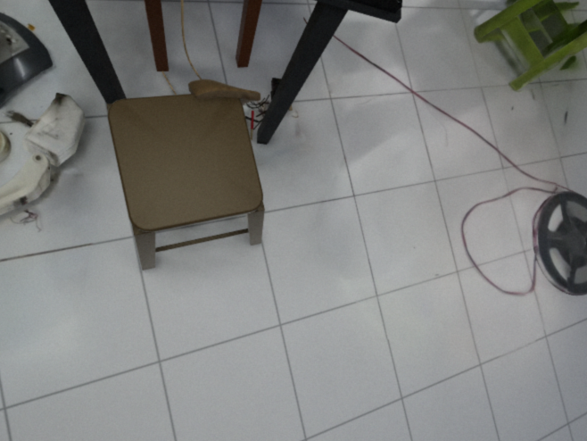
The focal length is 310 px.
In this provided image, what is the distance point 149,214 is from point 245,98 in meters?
0.325

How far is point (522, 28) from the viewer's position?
4.700ft

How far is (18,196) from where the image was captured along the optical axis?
0.831 meters

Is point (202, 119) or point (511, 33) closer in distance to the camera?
point (202, 119)

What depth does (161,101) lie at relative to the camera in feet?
2.048

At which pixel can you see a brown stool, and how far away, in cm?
(152, 144), 60.8 cm

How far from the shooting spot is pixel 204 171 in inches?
24.87

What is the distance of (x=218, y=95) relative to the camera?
0.653m

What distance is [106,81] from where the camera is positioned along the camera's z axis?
0.771 metres

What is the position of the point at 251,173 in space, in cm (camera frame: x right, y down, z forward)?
(-9.3, -10.2, 66.1)

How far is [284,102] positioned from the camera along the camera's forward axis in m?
0.856

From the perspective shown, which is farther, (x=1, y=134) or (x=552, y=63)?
(x=552, y=63)

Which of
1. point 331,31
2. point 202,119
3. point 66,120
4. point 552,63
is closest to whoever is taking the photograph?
point 331,31

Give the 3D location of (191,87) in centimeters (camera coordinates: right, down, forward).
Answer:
(-22.0, -28.6, 65.9)

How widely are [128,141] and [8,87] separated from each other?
65.8cm

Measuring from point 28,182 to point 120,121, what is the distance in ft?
1.561

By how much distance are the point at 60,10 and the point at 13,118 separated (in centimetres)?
56.3

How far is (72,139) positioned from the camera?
864mm
